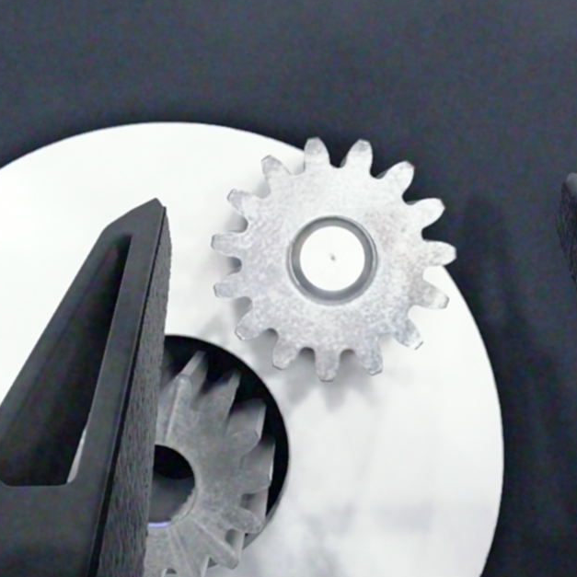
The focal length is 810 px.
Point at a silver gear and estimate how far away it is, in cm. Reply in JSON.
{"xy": [267, 280], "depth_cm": 13.9}
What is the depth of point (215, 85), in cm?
17.2
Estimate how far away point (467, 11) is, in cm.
16.9
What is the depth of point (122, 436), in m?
0.078
